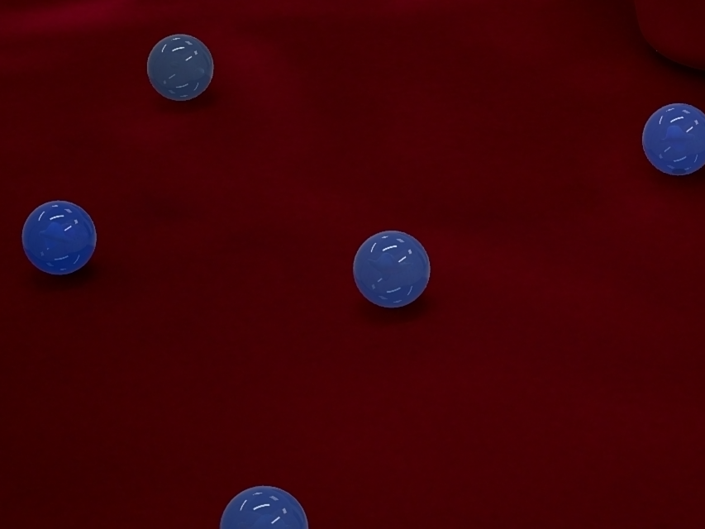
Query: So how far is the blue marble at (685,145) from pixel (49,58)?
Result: 6.1 inches
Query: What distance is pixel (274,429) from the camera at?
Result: 20.4 inches
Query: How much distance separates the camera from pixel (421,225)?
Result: 22.9 inches
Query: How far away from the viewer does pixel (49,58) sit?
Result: 26.4 inches
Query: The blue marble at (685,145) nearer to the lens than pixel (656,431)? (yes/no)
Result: No
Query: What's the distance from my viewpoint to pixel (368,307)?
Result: 21.9 inches
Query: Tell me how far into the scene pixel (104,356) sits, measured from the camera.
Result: 21.5 inches
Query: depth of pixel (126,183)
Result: 24.0 inches
